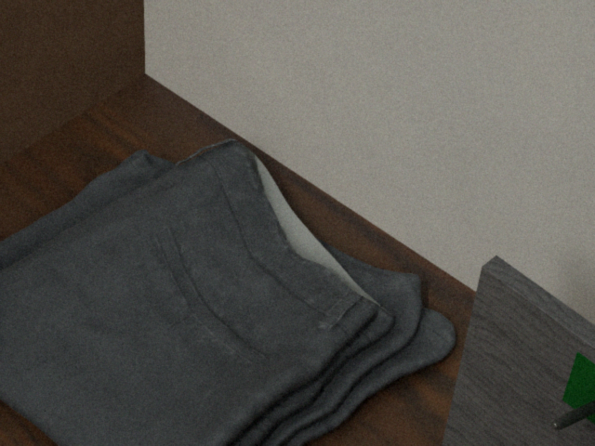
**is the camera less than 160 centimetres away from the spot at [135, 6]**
Yep

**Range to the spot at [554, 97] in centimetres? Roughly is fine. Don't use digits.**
Ninety-five centimetres

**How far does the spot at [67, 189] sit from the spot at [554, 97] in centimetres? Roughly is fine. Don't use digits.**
Forty-one centimetres

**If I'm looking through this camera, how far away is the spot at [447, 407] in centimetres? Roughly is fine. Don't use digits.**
One hundred four centimetres

